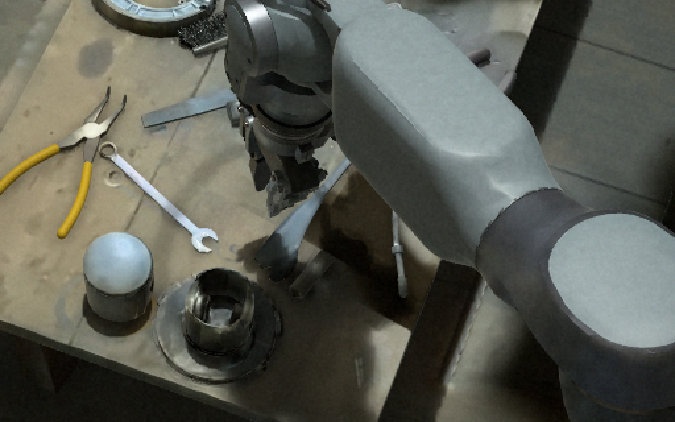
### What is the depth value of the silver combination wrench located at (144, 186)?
1.46 m.

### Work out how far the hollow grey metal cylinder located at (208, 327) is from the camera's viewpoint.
1.34 m.

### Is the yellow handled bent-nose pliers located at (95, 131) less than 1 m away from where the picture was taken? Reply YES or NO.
NO.

